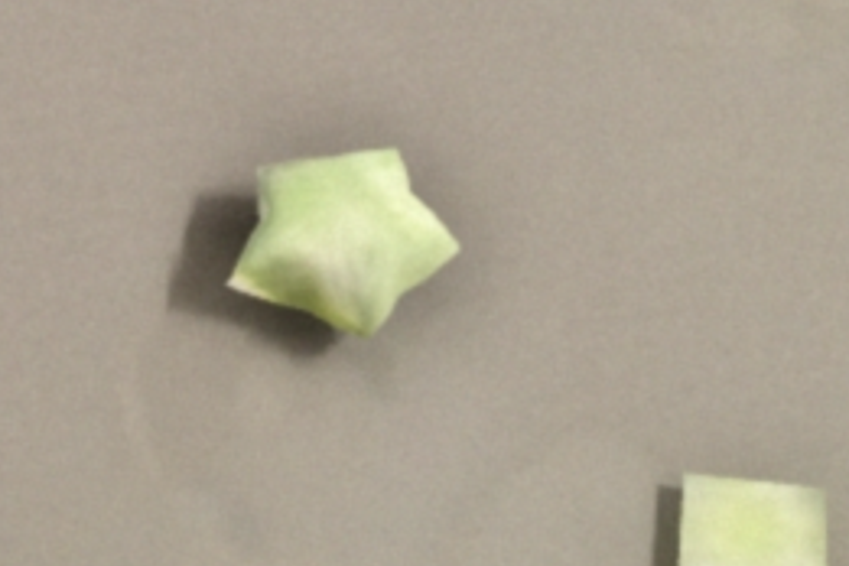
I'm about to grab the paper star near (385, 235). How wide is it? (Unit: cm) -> 1.4
